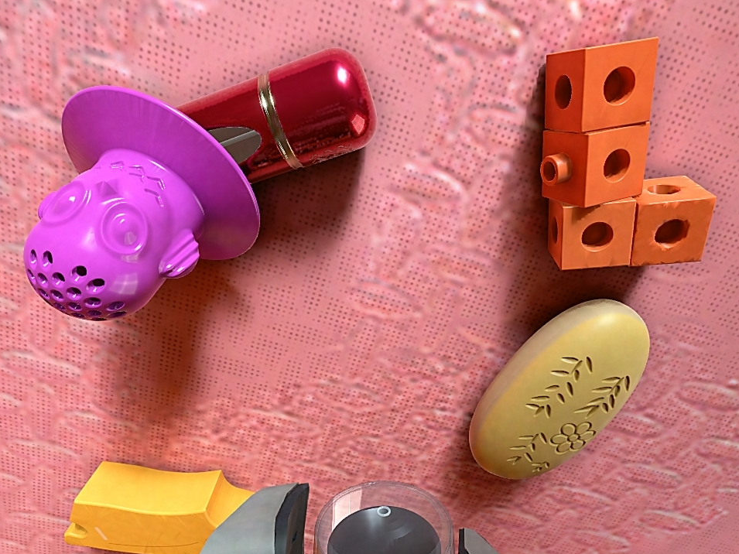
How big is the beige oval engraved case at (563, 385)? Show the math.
Actual size ≈ 7.7 cm
Endpoints: (482, 468), (636, 313)
Size in pixels = √((636 − 482)² + (468 − 313)²) = 218 px
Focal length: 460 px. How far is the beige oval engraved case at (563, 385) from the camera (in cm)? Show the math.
Distance from the camera = focal length × actual size ÷ size in pixels = 460 × 7.7 ÷ 218 = 16.2 cm
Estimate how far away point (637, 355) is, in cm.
14.9
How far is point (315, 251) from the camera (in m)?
0.158
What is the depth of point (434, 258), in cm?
15.9
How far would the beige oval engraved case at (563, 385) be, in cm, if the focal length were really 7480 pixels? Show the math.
Distance from the camera = focal length × actual size ÷ size in pixels = 7480 × 7.7 ÷ 218 = 264.2 cm
